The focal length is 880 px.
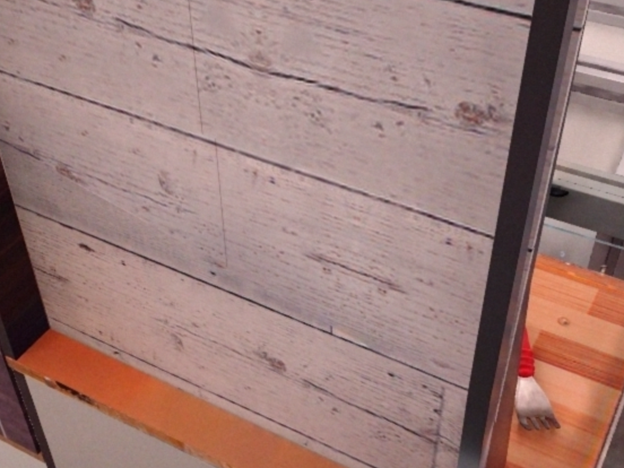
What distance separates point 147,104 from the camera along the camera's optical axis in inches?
17.52

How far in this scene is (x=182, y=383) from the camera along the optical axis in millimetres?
596

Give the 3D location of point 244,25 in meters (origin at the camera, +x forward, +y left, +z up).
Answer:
(0.383, 0.029, 0.090)

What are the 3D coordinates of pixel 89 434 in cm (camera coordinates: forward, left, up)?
(63.5, 16.0, -14.5)

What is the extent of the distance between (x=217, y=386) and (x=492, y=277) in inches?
10.68

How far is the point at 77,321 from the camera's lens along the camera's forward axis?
2.027ft

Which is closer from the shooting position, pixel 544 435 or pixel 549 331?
pixel 544 435

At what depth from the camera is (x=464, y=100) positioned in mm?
349

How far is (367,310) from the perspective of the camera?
0.455m

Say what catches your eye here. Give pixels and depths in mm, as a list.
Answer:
- fork (530, 397): 594 mm

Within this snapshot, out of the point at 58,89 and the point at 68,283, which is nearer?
the point at 58,89

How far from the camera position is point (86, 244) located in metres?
0.552

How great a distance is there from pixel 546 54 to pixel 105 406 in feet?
1.363

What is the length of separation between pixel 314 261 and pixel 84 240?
17.4cm

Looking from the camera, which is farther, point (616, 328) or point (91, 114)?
point (616, 328)

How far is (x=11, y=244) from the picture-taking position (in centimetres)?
57.7

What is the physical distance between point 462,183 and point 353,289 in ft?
0.331

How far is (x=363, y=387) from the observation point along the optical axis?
496mm
